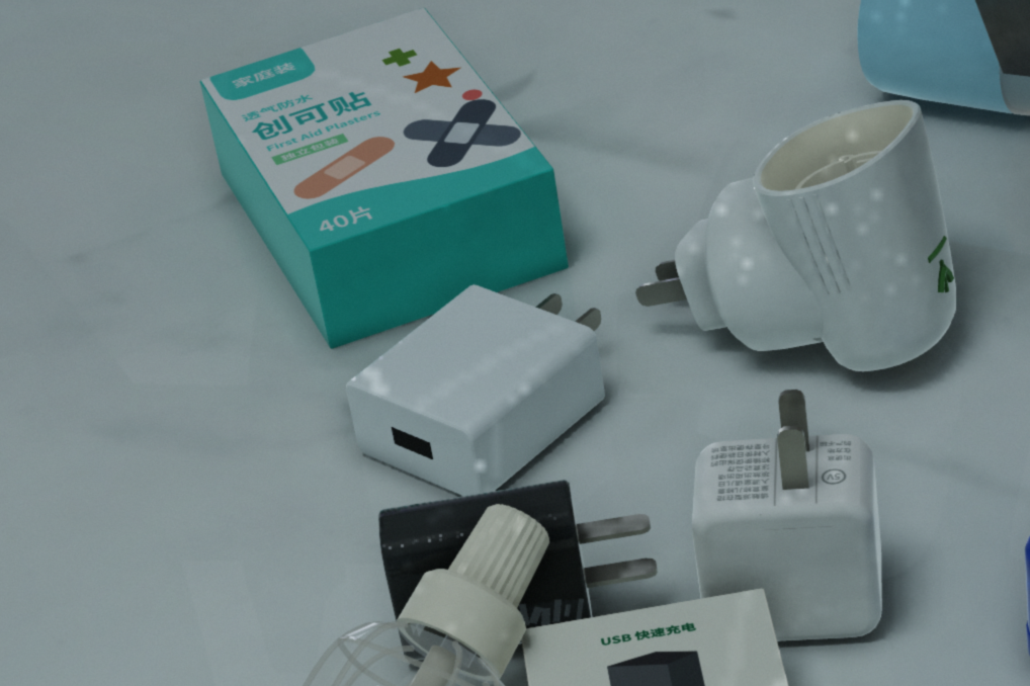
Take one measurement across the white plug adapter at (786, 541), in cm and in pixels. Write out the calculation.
Real span ≈ 5.5 cm
Endpoints: (779, 395), (791, 640)
Span in the image = √((791 - 779)² + (640 - 395)²) = 245 px
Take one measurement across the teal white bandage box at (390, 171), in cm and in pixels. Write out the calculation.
Real span ≈ 8.0 cm
Endpoints: (249, 220), (520, 127)
Span in the image = √((520 - 249)² + (220 - 127)²) = 287 px
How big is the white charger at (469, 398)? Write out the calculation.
Real span ≈ 5.6 cm
Endpoints: (387, 463), (569, 319)
Span in the image = √((569 - 387)² + (463 - 319)²) = 232 px
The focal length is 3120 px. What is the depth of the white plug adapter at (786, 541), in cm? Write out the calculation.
Depth = focal length · real span / span in the image = 3120 · 5.5 / 245 = 70.0 cm
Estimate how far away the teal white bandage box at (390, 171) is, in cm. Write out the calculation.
Depth = focal length · real span / span in the image = 3120 · 8.0 / 287 = 87.0 cm
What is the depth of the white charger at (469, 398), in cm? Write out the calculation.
Depth = focal length · real span / span in the image = 3120 · 5.6 / 232 = 75.3 cm
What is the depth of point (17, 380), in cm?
81.3
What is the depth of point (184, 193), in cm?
86.9
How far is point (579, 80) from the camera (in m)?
0.881
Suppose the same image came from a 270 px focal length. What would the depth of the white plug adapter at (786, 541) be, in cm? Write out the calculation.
Depth = focal length · real span / span in the image = 270 · 5.5 / 245 = 6.1 cm
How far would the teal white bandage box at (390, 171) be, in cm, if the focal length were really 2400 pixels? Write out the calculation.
Depth = focal length · real span / span in the image = 2400 · 8.0 / 287 = 66.9 cm
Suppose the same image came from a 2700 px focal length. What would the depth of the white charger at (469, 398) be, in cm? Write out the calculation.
Depth = focal length · real span / span in the image = 2700 · 5.6 / 232 = 65.2 cm
